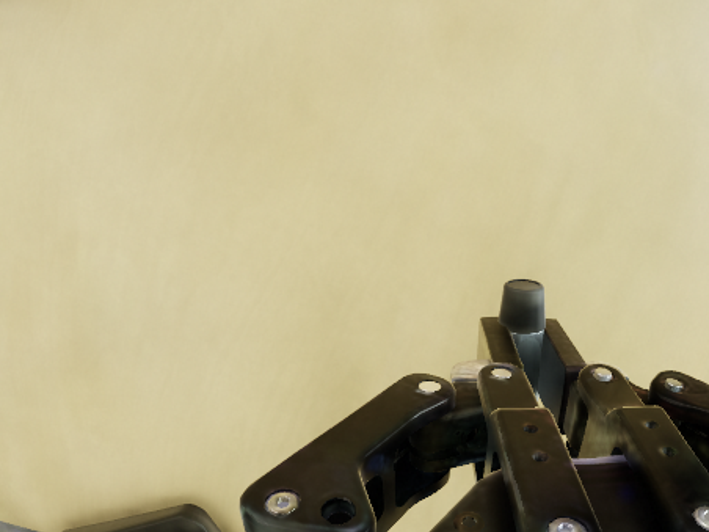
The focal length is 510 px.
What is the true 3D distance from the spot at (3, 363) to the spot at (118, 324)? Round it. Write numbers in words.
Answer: Ten centimetres.
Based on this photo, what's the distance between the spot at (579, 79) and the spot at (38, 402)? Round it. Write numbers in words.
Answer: Thirty-three centimetres.
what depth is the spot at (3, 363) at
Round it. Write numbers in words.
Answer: Twenty-five centimetres.
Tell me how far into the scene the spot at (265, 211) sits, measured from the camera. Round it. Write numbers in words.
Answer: Twenty-one centimetres.
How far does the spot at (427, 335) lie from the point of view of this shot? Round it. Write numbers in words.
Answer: Twenty-two centimetres.
